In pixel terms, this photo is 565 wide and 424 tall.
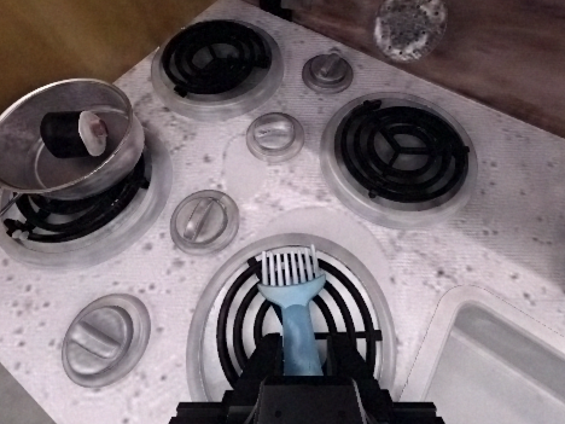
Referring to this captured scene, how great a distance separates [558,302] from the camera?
0.175 metres

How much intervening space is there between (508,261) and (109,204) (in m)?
0.304

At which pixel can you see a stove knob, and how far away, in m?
(331, 75), 0.239 m

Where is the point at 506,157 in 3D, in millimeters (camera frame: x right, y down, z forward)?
(202, -50, 212)

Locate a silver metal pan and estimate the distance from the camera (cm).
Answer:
(12, 132), 20.2 cm

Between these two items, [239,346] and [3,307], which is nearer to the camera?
[239,346]

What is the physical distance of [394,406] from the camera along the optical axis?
0.106 meters

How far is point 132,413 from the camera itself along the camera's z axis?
0.579ft

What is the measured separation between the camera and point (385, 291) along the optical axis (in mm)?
186

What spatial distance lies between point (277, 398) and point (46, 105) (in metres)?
0.265

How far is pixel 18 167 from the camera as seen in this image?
20.4cm

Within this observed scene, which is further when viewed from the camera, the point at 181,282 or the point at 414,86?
the point at 414,86

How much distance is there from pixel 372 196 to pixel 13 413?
1.032m

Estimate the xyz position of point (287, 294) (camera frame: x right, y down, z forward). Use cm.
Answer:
(0.5, 4.7, 15.8)

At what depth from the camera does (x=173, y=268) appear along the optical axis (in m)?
0.202

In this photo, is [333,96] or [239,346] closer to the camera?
[239,346]

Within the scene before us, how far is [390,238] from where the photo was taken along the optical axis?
0.197m

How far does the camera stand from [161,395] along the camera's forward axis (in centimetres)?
17.8

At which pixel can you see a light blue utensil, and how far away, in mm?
(298, 315), 152 mm

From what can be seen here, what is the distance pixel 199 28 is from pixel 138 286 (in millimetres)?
258
